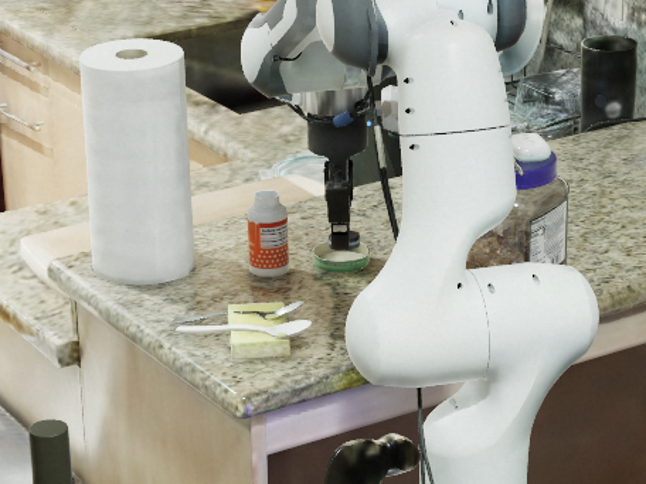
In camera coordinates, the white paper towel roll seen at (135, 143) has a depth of 2.72 m.
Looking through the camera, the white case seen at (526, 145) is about 2.67 m away.
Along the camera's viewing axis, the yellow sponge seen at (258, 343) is 2.57 m out.
